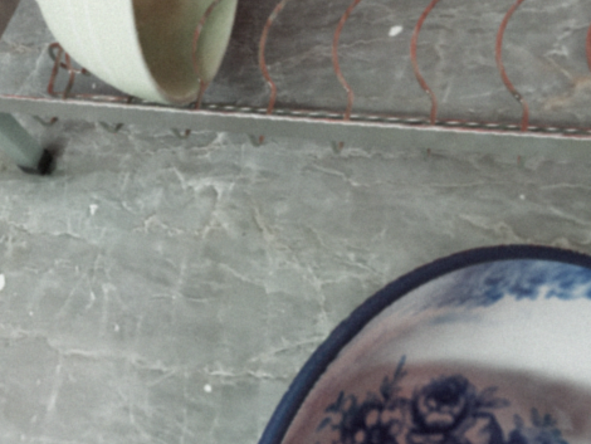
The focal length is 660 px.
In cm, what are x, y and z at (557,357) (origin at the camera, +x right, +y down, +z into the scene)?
(5.4, 2.8, 14.2)

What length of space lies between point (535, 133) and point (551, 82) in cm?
12.0

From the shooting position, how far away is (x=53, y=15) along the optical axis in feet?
0.758

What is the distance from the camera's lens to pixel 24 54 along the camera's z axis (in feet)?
1.273

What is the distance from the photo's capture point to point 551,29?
1.066 feet

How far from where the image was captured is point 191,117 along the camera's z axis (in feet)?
0.792

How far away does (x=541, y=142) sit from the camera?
0.211 m

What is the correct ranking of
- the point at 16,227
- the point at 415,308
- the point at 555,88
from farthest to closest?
the point at 16,227
the point at 555,88
the point at 415,308

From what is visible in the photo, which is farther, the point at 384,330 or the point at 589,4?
the point at 589,4

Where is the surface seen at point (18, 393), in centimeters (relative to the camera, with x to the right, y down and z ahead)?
(-12.6, 7.8, 29.8)

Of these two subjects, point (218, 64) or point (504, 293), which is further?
point (218, 64)

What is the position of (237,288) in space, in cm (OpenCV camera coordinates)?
(-2.7, 3.0, 29.9)

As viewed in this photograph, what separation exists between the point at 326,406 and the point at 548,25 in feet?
0.870

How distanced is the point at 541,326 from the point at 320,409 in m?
0.047

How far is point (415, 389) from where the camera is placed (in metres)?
0.142

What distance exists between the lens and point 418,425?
14.3 cm

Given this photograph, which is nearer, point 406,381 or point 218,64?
point 406,381

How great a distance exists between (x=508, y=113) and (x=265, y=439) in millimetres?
256

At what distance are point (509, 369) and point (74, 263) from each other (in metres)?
0.234

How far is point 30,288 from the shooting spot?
12.56 inches

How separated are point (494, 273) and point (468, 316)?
0.059 feet

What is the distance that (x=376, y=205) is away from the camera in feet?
0.996

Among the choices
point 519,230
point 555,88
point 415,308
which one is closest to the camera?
point 415,308
